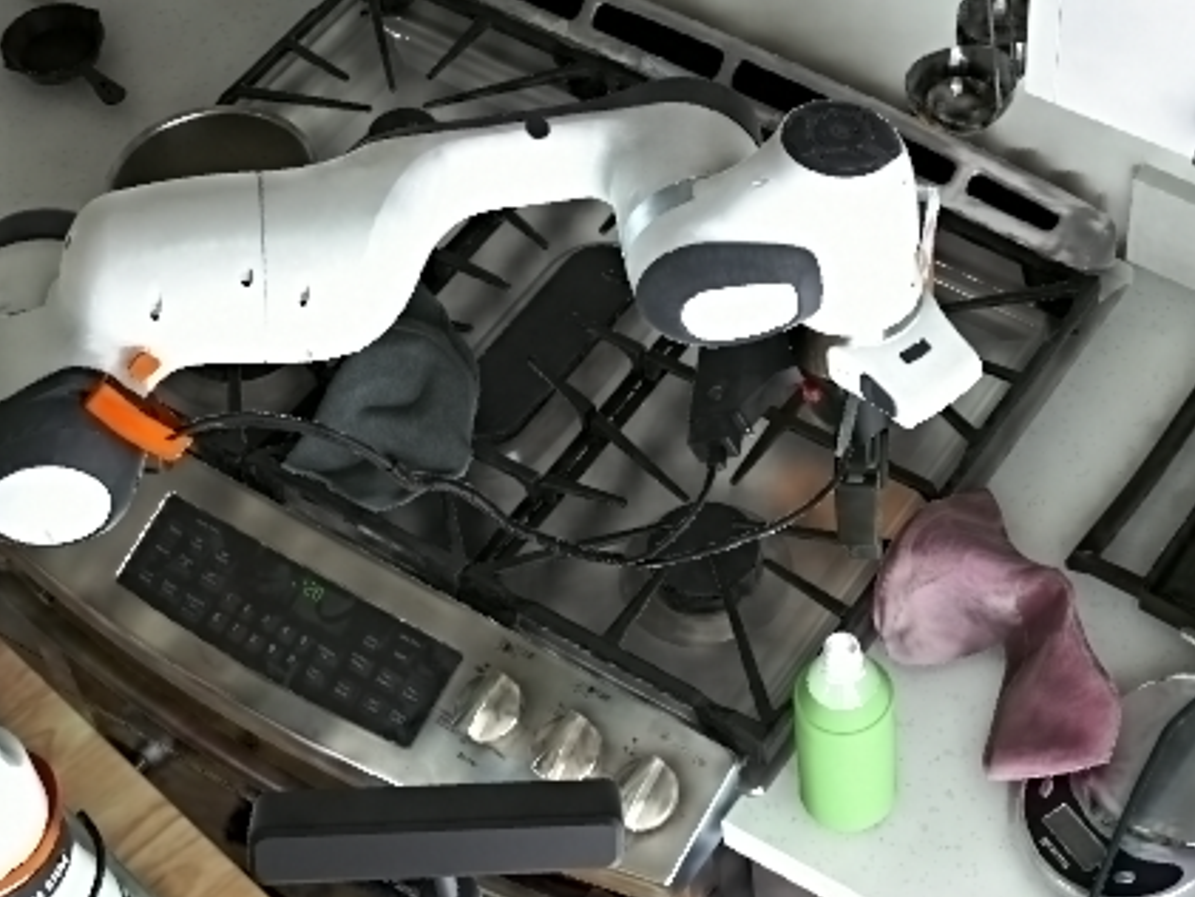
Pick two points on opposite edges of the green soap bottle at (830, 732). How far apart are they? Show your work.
Physical span ≈ 7.1 cm
Edges: (794, 735), (896, 729)
Span in the image = √((896 - 794)² + (735 - 729)²) = 102 px
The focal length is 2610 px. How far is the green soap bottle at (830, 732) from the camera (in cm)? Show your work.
Depth = focal length · physical span / span in the image = 2610 · 7.1 / 102 = 181.7 cm
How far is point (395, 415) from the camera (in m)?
2.046
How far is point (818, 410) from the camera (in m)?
1.672
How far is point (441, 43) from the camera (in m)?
2.424
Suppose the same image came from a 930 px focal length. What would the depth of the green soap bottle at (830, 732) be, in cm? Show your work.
Depth = focal length · physical span / span in the image = 930 · 7.1 / 102 = 64.7 cm
